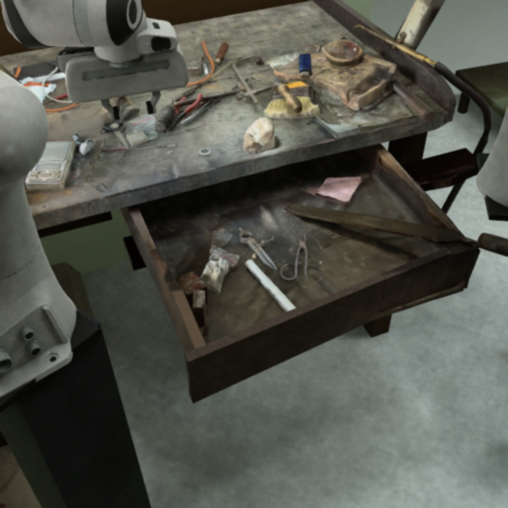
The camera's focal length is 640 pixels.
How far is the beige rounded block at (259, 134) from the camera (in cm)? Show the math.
Actual span ≈ 6.5 cm
Edges: (259, 118), (259, 153)
Span in pixels = 153 - 118 = 35 px
Depth = focal length × actual span / span in pixels = 640 × 6.5 / 35 = 118.9 cm
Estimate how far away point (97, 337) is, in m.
0.871
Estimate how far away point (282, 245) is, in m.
1.130
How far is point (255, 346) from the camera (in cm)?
92.3
